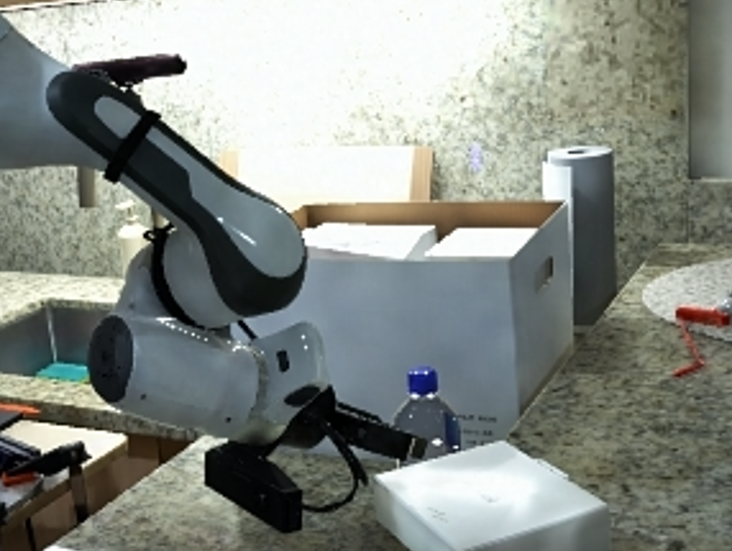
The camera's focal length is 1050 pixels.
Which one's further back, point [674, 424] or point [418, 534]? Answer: point [674, 424]
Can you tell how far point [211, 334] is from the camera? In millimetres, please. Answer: 912
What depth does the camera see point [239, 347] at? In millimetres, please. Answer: 925
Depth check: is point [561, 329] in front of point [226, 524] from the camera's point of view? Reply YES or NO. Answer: NO
